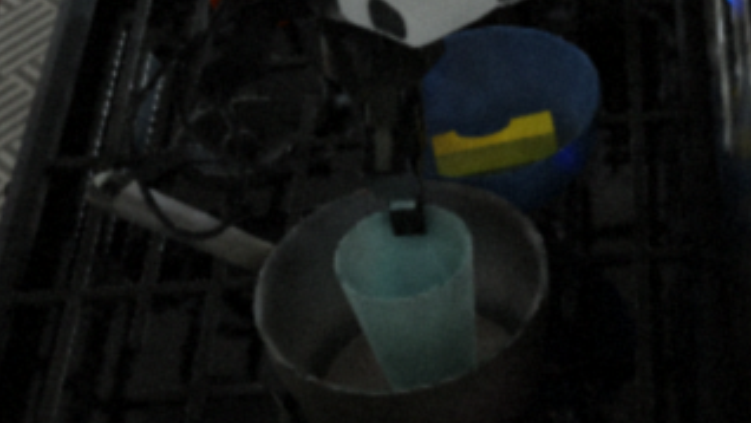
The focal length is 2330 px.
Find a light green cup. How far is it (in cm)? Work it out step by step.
Location: (393, 277)
Edges: (359, 318), (472, 268)
Size in the image = sqrt((472 - 359)^2 + (318 - 268)^2) = 124 px
Actual size: about 7.8 cm
Distance from the camera = focal length * actual size / size in the image = 2330 * 7.8 / 124 = 146.6 cm
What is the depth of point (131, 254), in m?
1.801
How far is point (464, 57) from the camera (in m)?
1.766
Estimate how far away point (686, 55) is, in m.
1.819
